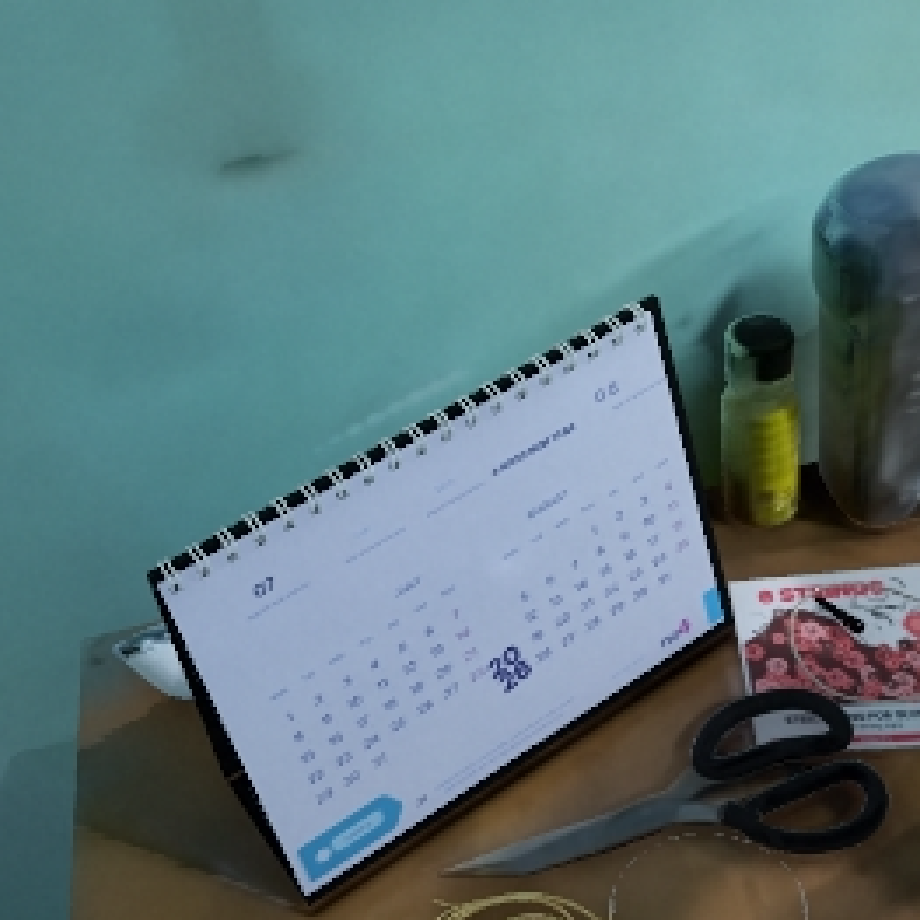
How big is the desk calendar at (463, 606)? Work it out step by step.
Actual span ≈ 25.4 cm
Endpoints: (213, 745), (698, 477)
Span in pixels = √((698 − 213)² + (745 − 477)²) = 554 px
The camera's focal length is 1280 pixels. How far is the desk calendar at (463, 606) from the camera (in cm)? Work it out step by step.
Depth = focal length × actual span / span in pixels = 1280 × 25.4 / 554 = 58.7 cm
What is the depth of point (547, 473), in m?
0.557
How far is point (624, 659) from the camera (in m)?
0.610
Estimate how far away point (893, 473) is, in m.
0.634
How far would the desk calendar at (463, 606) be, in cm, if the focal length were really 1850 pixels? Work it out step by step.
Depth = focal length × actual span / span in pixels = 1850 × 25.4 / 554 = 84.8 cm
